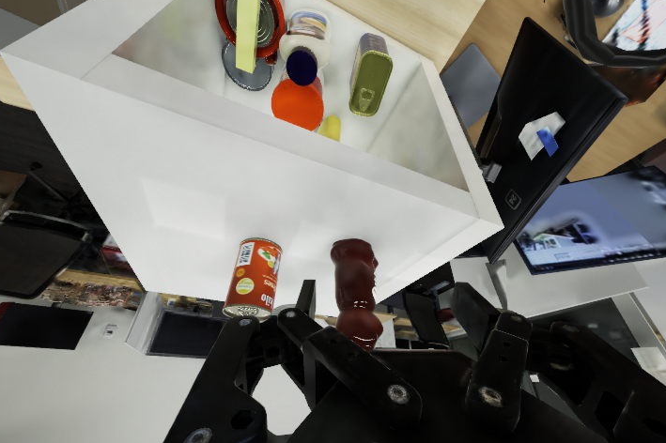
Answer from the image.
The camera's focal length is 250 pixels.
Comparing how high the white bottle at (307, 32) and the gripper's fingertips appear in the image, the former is higher.
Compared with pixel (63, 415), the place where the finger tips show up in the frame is higher.
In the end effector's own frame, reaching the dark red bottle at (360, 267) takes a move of 0.5cm to the left, 2.6cm down and 9.7cm forward.
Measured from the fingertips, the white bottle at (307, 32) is 37.7cm away.
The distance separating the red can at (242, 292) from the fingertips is 15.9cm.
